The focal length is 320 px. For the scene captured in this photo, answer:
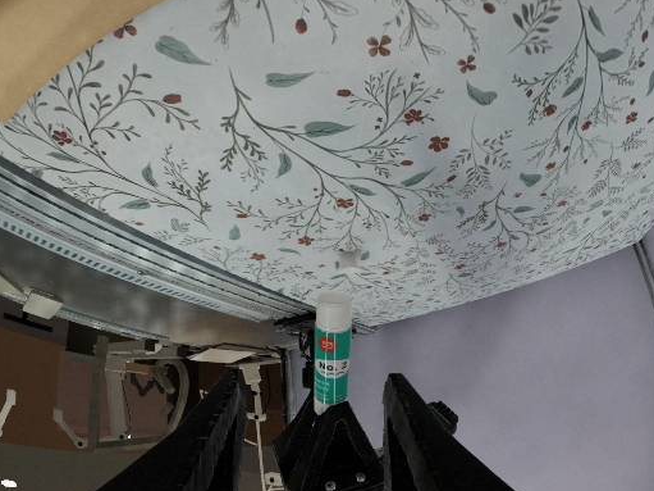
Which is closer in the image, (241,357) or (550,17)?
(550,17)

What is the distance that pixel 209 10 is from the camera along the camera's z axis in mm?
112

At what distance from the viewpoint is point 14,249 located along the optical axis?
0.892 feet

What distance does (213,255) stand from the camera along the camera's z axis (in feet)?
1.110

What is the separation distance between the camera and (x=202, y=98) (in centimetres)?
15.9

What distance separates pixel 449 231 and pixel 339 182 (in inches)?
6.34

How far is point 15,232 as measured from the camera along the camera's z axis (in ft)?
0.779

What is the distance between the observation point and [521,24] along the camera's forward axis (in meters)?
0.122

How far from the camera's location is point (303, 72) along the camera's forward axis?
0.153 m

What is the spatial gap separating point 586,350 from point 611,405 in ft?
0.507

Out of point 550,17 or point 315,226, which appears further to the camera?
point 315,226

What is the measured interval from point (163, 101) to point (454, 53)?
6.70 inches

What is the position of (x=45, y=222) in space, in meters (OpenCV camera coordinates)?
(-0.295, -0.023, 0.237)

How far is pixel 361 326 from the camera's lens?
734 millimetres

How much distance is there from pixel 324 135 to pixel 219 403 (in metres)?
0.171

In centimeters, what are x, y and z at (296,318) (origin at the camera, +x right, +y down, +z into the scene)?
(-5.7, 13.7, 58.0)

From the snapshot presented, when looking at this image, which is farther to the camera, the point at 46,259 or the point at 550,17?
the point at 46,259

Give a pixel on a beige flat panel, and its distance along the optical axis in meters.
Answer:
(220,357), 0.910 meters

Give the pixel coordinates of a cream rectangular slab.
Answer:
(44,303)
